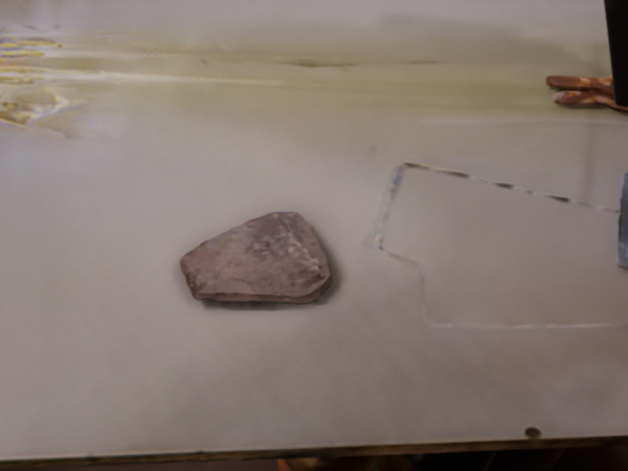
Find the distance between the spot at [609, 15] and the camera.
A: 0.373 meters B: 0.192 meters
A
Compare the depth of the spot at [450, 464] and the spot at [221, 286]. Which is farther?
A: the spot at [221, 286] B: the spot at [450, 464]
B
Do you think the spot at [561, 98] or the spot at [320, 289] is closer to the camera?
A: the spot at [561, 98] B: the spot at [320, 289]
B
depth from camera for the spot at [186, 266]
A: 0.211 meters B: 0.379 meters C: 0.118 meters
B
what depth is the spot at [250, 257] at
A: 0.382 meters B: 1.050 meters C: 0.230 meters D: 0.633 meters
A
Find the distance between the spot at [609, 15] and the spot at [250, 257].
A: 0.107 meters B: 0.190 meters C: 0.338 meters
B
